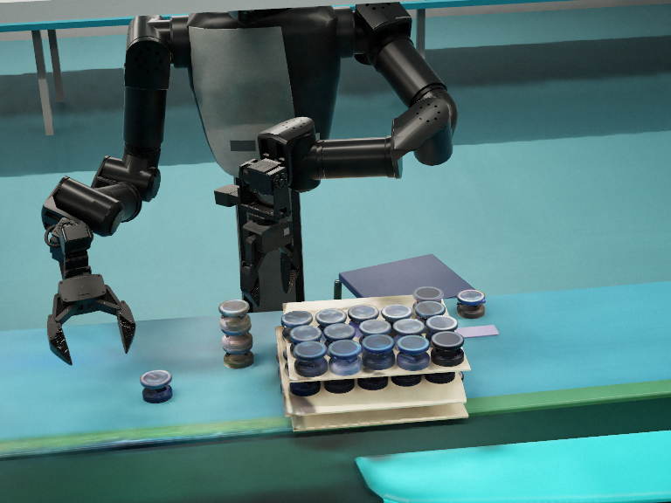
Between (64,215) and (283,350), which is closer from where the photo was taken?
(64,215)

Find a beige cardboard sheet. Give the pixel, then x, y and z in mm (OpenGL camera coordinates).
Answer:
(315, 405), at (-36, -283, -2038)

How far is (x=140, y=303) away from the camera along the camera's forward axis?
13.264 feet

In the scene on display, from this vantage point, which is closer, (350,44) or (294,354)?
(294,354)

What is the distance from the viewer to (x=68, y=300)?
195.7cm

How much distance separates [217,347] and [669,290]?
1.02 meters

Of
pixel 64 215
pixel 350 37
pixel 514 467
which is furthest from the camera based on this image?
pixel 350 37

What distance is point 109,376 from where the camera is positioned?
223.0 centimetres

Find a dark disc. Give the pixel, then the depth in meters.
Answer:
(236, 359), 2.244 meters

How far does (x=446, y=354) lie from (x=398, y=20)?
2.161 feet

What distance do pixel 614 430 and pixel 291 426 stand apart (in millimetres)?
591

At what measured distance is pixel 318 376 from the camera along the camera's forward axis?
202.6 centimetres

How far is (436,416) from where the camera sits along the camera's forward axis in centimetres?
205.7

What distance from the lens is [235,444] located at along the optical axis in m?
2.02

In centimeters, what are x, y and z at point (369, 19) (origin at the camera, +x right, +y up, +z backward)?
(6.6, 45.3, -217.2)

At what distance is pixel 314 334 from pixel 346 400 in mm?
139

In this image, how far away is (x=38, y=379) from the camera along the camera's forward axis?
2.23 m

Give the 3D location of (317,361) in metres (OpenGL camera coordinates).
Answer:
(-0.033, -0.201, -2.041)

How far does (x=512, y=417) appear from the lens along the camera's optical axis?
81.72 inches
